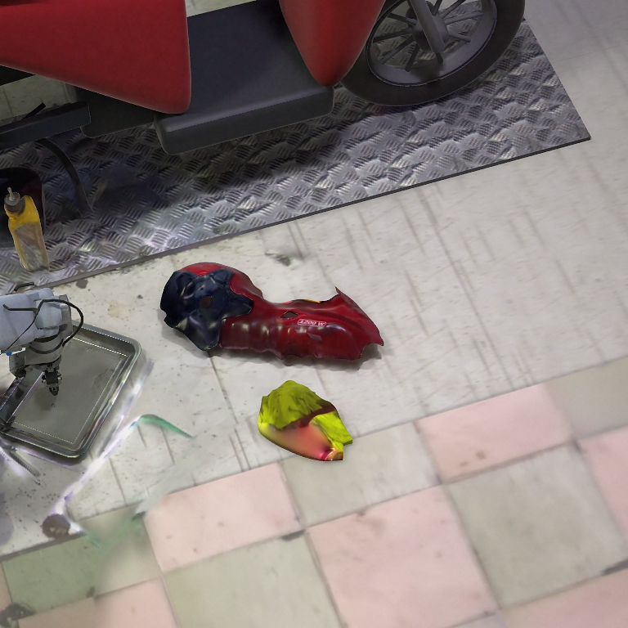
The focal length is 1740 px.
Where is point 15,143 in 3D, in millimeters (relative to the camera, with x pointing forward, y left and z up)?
(3708, 636, 364)

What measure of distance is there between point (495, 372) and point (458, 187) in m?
0.52

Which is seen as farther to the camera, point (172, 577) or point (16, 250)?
point (16, 250)

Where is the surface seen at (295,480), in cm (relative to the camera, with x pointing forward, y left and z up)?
(361.7, 3.8, -34.6)

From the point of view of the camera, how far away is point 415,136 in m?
4.14

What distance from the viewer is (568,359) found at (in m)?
3.79

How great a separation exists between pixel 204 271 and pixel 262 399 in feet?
1.11

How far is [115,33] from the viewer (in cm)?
348.2

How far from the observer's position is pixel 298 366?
377.7 cm

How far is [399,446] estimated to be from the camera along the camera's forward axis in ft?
12.03

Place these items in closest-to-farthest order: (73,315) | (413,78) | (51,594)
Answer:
(51,594) < (73,315) < (413,78)

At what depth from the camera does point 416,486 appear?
11.848 ft

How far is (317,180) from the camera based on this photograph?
4065 mm

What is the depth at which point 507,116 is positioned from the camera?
4.18 meters

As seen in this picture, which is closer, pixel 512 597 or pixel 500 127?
pixel 512 597

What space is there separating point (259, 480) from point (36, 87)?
1.23m

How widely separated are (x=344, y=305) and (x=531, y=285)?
0.43m
